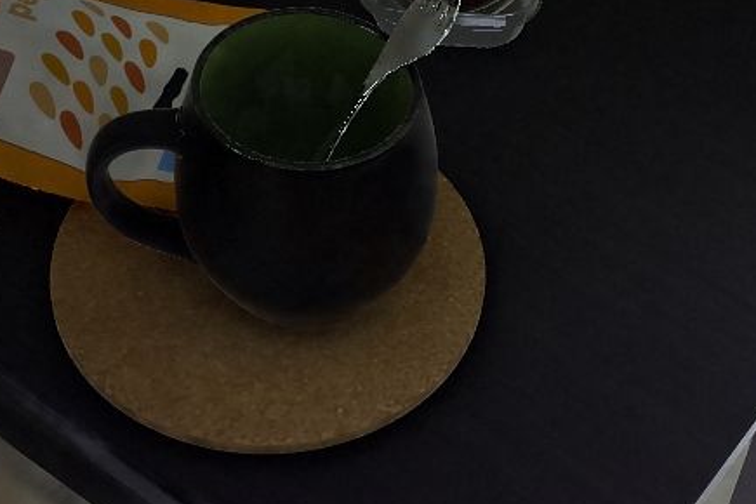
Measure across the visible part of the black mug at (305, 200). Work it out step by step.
Physical size ~ 11.7 cm
Opposite edges: (195, 62), (382, 297)
Apparent size = sqrt((382 - 195)**2 + (297 - 62)**2) = 300 px
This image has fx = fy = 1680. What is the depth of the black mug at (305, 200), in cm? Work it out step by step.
Depth = focal length * physical size / apparent size = 1680 * 11.7 / 300 = 65.5 cm
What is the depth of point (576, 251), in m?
0.748
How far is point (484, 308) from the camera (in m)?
0.722
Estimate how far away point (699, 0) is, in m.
0.863
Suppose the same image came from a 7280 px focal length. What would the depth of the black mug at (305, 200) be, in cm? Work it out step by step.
Depth = focal length * physical size / apparent size = 7280 * 11.7 / 300 = 283.9 cm
